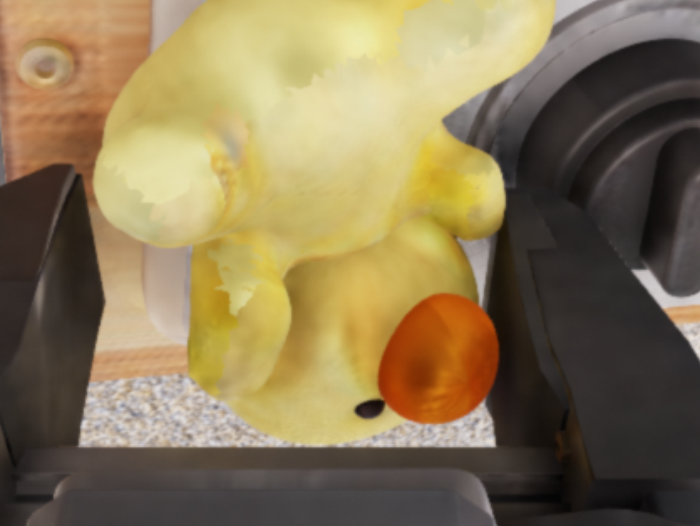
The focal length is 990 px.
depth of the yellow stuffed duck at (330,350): 11.4 cm
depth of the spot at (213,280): 10.5 cm
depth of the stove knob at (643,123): 12.8 cm
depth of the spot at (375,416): 12.2 cm
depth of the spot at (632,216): 13.5 cm
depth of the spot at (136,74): 10.1 cm
